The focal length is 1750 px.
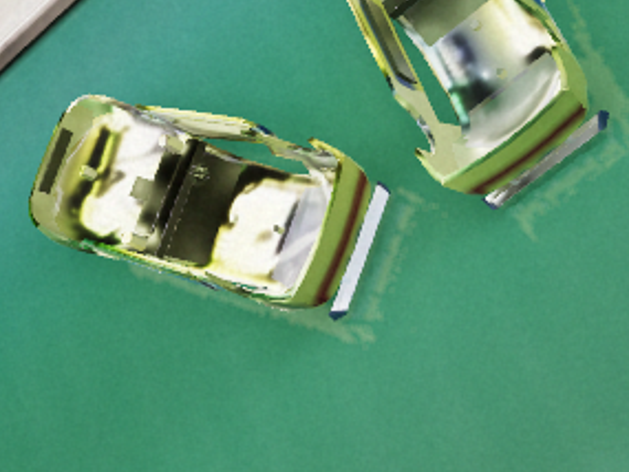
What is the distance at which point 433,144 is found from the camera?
1.678 feet

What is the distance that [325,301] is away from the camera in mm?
523

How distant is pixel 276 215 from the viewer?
1.850ft

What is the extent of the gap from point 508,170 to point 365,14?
7.7 centimetres

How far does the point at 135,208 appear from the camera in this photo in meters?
0.592

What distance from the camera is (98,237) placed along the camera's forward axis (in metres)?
0.594

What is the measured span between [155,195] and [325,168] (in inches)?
2.66

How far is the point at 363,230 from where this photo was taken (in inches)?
20.99

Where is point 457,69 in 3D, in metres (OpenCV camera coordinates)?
(0.044, -0.051, 0.537)

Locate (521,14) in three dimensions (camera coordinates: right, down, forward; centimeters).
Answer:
(6.3, -6.7, 52.8)

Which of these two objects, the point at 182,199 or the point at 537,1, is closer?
the point at 537,1

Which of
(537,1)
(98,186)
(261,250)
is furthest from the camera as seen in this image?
(98,186)

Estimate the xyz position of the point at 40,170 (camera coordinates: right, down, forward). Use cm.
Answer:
(-9.3, -2.2, 59.8)

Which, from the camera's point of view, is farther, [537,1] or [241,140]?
[241,140]

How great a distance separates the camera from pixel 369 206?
535mm

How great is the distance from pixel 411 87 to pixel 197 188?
0.308ft

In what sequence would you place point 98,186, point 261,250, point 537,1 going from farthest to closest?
point 98,186
point 261,250
point 537,1

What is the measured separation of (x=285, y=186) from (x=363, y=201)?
0.152 feet

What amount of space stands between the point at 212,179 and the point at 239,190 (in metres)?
0.011

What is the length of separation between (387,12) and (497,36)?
37mm

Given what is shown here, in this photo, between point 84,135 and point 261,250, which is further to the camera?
point 84,135

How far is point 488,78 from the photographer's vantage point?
52.8 cm

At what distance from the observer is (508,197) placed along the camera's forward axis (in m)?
0.506
